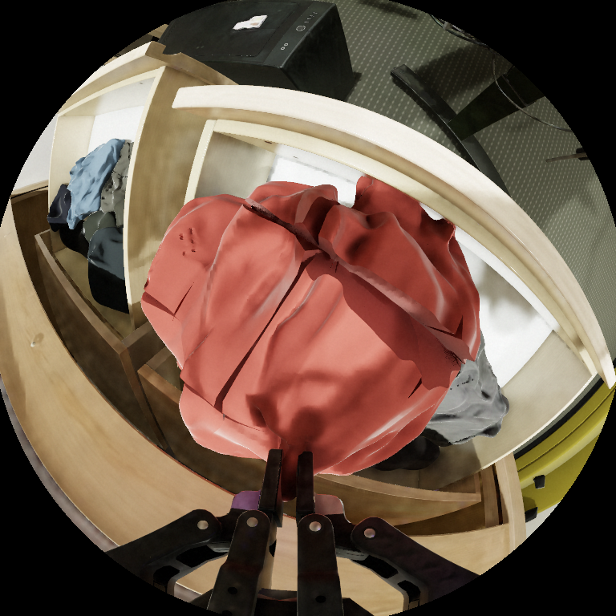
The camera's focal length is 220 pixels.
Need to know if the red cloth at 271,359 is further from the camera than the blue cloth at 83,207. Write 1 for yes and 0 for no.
0
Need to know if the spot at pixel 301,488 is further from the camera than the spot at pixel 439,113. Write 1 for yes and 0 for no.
0
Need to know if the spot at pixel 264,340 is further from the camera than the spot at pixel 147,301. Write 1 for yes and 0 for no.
0
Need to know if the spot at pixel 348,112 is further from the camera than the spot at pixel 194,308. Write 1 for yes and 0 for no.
0
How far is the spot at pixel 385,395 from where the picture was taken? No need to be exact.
9 cm.
